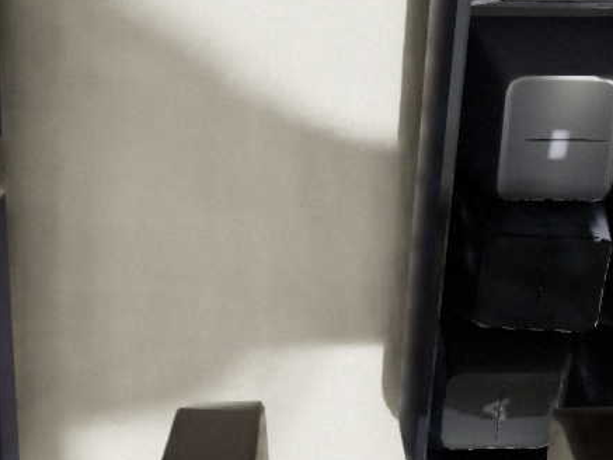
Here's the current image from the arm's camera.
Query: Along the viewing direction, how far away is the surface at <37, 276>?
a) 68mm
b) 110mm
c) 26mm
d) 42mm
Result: b
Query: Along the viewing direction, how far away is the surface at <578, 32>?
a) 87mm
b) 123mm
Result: a
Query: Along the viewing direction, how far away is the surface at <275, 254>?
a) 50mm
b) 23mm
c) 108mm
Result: c
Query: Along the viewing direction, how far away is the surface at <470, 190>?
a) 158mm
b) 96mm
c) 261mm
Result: b
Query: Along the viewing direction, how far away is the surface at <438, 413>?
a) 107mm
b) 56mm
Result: a
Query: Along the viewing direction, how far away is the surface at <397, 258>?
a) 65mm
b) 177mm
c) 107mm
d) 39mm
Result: c
